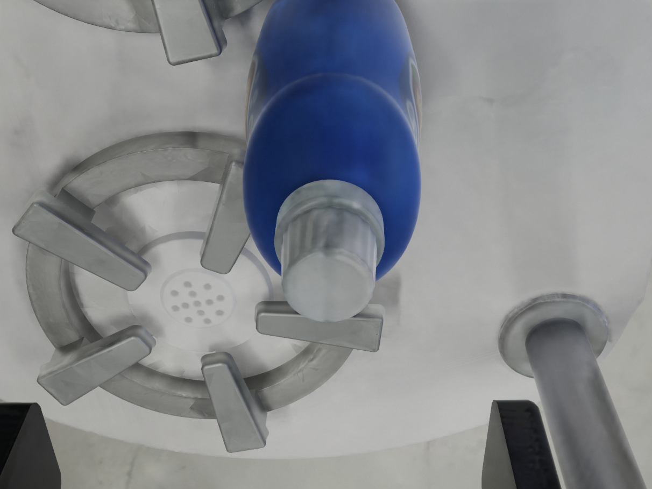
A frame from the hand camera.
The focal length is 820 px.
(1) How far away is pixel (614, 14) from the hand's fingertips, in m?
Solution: About 0.191 meters from pixel (614, 14).
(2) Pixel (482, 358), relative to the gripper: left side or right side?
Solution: Right!
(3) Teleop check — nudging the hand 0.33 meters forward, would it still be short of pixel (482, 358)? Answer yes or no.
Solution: no
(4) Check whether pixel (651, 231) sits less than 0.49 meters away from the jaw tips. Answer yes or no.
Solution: yes
